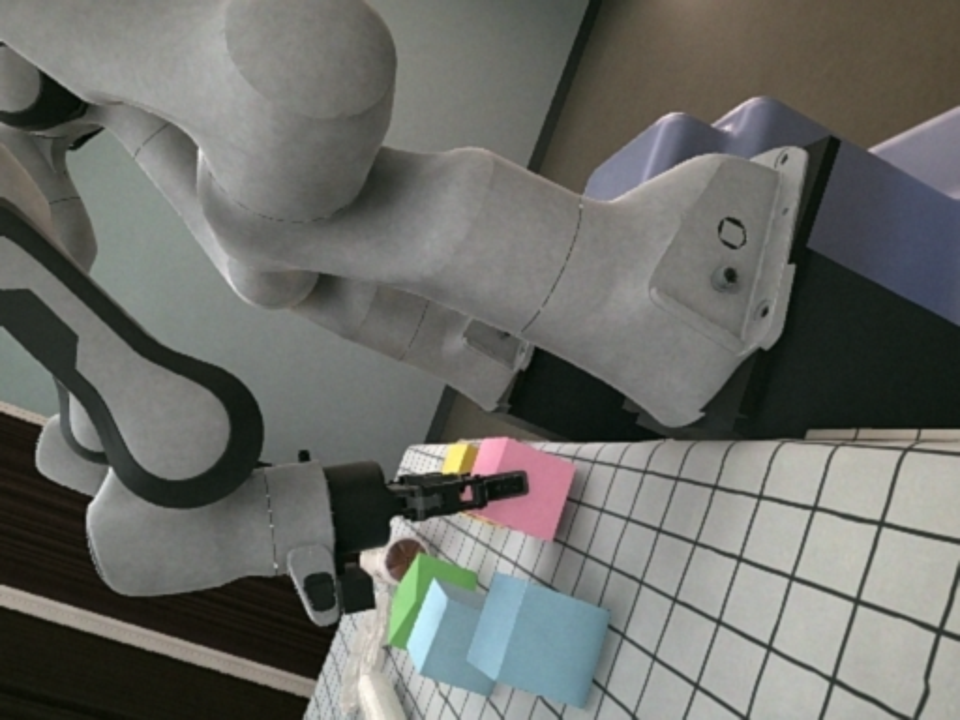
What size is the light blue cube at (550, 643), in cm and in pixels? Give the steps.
Real size ≈ 9.2 cm
Edges: (480, 620), (597, 659)
Apparent size = √((597 - 480)² + (659 - 620)²) = 123 px
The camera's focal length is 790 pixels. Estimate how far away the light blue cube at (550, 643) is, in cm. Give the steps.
Distance from the camera = focal length · real size / apparent size = 790 · 9.2 / 123 = 59.1 cm
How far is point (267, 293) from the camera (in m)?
0.90
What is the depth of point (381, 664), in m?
1.07
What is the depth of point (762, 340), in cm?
51.6
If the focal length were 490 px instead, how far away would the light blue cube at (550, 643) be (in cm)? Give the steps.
Distance from the camera = focal length · real size / apparent size = 490 · 9.2 / 123 = 36.7 cm
